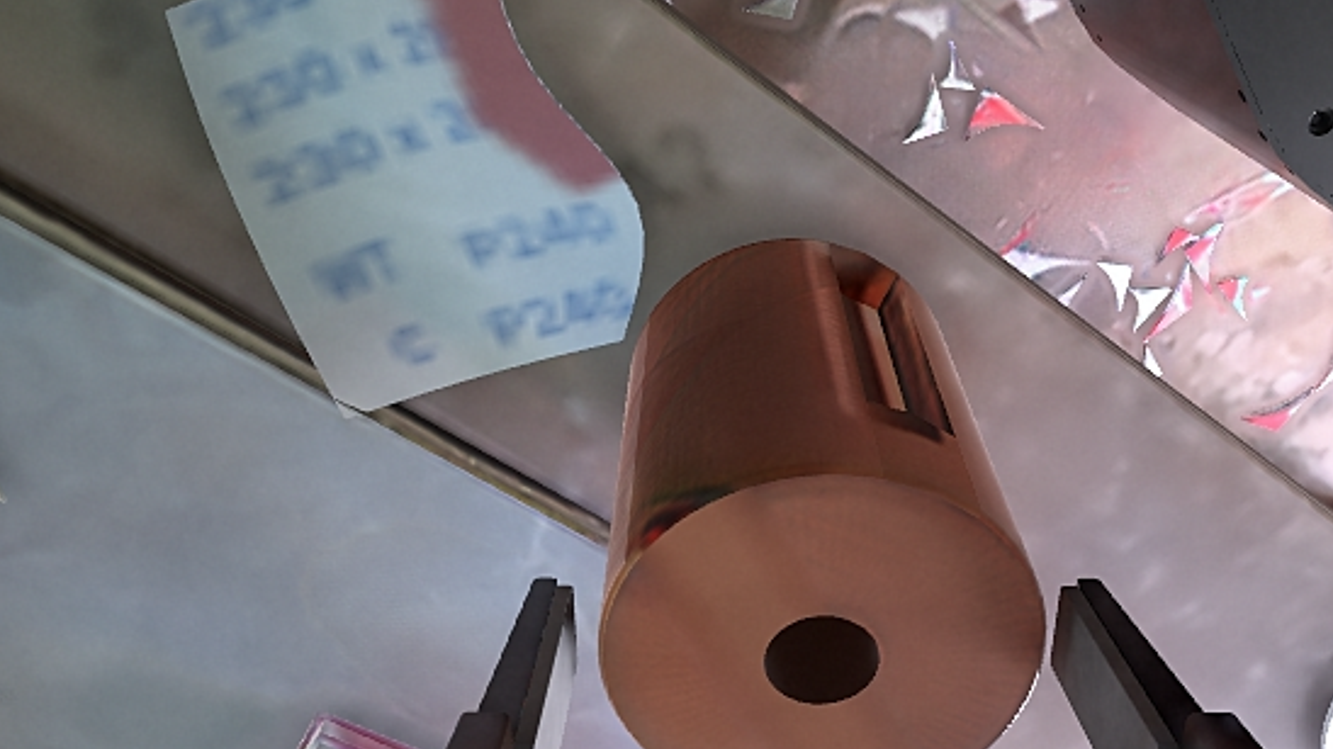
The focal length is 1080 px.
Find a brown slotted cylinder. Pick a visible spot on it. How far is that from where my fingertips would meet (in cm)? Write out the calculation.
Where the fingertips would meet: at (815, 624), depth ≈ 20.3 cm
Brown slotted cylinder: at (862, 494), depth ≈ 17.2 cm
Ahead = object depth - fingertip depth = 17.2 - 20.3 = -3.1 cm
Right of the fingertips ≈ 0.5 cm
Down from the fingertips ≈ -2.5 cm
Distance = √(ahead² + right² + down²) = √((-3.1)² + 0.5² + (-2.5)²) = 4.0 cm
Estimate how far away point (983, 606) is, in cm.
18.4
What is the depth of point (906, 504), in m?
0.173
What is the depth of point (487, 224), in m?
0.246
